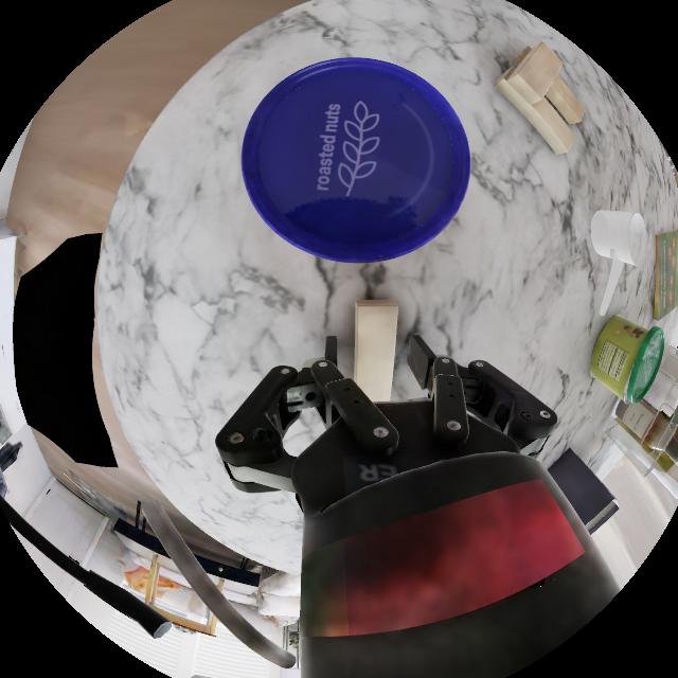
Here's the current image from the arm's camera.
Q: Taking depth into account, what's the distance between the can at (622, 354) and the wooden block at (373, 363)?
A) 0.131 metres
B) 0.264 metres
A: B
Q: The translucent measuring cup at (610, 234) and the green container at (629, 387): distance?
A) 0.147 metres
B) 0.053 metres
C) 0.088 metres
A: A
Q: Using depth, how far is point (468, 503) from point (120, 399)?
A) 0.075 metres
B) 0.291 metres
C) 0.573 metres
D) 0.148 metres
A: B
